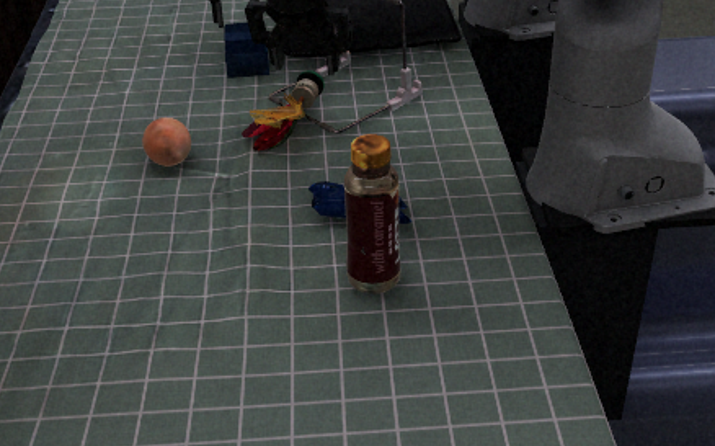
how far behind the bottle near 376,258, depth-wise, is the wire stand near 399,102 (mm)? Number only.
343

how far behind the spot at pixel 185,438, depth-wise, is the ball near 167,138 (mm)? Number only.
330

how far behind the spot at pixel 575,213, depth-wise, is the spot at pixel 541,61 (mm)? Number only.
436

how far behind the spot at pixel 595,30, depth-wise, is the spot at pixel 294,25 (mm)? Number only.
228

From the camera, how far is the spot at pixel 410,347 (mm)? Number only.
949

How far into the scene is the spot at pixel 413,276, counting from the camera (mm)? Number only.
1036

